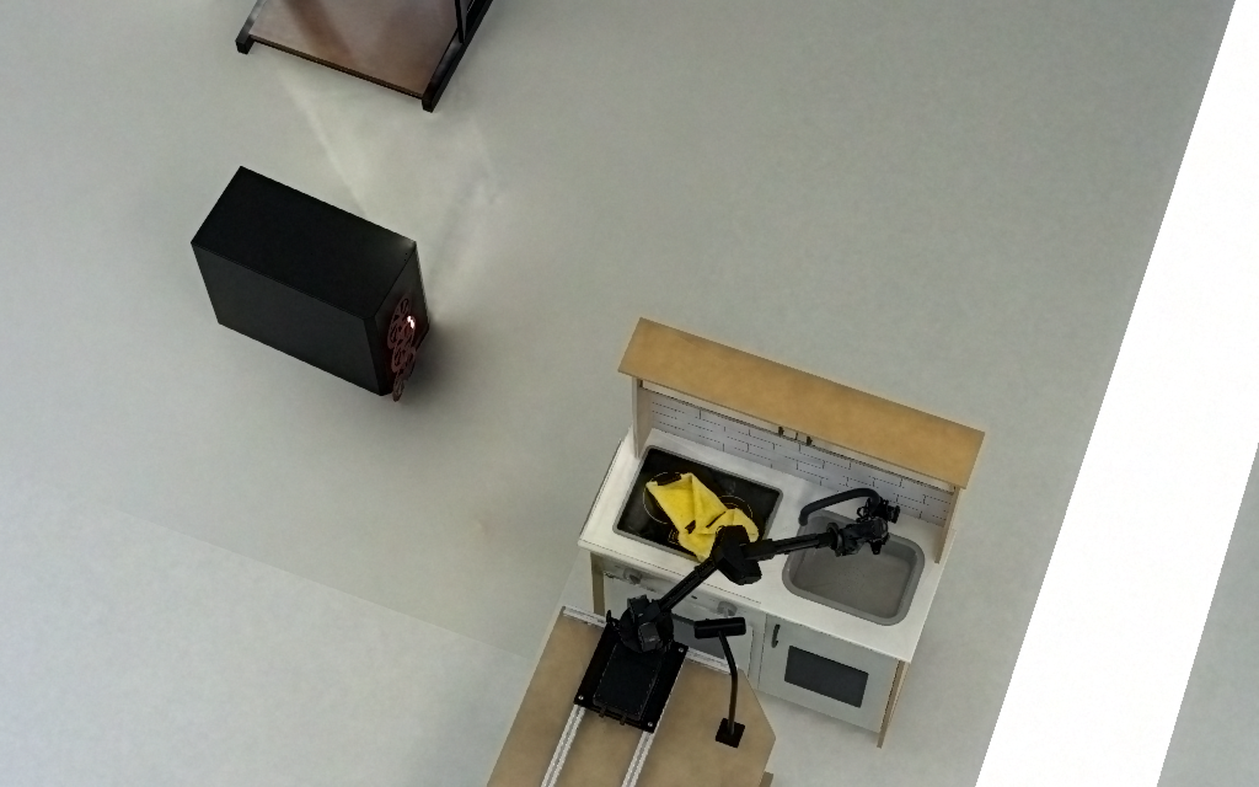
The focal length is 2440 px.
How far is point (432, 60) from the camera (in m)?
5.68
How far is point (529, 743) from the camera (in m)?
4.46
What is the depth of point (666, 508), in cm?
463.5
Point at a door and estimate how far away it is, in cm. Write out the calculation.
Location: (848, 696)
Edge pixels: (763, 652), (888, 696)
Size in pixels = √((888 − 763)² + (696 − 652)²) = 133 px
Physical size ≈ 25.6 cm
Distance from the camera = focal length × physical size / size in pixels = 2440 × 25.6 / 133 = 469.7 cm
